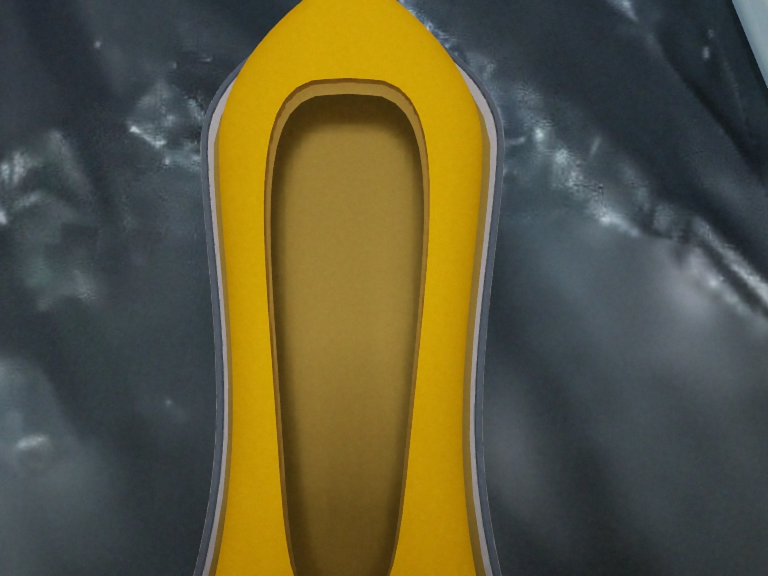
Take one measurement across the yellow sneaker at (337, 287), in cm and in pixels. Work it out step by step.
Actual size: about 6.1 cm
Edge pixels: (211, 287), (490, 289)
Size in the image = sqrt((490 - 211)^2 + (289 - 287)^2) = 279 px
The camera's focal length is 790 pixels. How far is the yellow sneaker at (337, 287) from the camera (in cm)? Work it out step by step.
Distance = focal length * actual size / size in the image = 790 * 6.1 / 279 = 17.3 cm
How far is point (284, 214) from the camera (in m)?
0.173
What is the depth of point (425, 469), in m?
0.139
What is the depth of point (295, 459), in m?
0.160
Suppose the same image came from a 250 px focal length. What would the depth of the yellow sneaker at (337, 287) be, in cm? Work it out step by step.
Distance = focal length * actual size / size in the image = 250 * 6.1 / 279 = 5.5 cm
